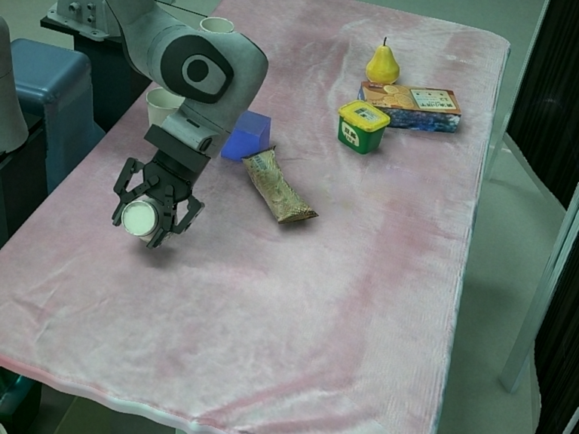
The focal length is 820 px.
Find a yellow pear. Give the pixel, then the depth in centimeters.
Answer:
(386, 73), 178.0 centimeters

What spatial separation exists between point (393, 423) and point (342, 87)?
87.9 cm

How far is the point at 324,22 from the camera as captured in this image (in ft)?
6.639

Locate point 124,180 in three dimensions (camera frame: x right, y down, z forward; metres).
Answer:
(-0.252, -0.056, 1.253)

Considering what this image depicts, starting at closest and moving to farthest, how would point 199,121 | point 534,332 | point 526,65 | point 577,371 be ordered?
point 199,121 → point 577,371 → point 534,332 → point 526,65

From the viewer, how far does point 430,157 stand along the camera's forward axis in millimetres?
1626

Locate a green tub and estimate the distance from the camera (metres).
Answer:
(359,136), 1.578 metres

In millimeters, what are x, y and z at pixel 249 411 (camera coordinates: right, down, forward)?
(-54, 259, 1100)

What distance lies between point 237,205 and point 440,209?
37.3cm

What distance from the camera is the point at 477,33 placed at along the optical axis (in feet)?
6.838

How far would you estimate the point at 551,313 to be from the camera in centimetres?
184.4

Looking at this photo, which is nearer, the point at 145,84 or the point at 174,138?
the point at 174,138

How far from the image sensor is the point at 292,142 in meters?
1.605

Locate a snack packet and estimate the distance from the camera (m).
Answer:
(281, 207), 1.405 m

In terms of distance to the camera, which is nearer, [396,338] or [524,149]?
[396,338]

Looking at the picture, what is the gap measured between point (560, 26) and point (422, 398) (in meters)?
1.536

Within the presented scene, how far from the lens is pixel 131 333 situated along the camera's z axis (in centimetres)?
118.2

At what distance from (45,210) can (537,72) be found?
1647 millimetres

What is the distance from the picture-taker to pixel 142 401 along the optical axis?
109.6cm

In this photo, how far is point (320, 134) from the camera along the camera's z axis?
64.54 inches
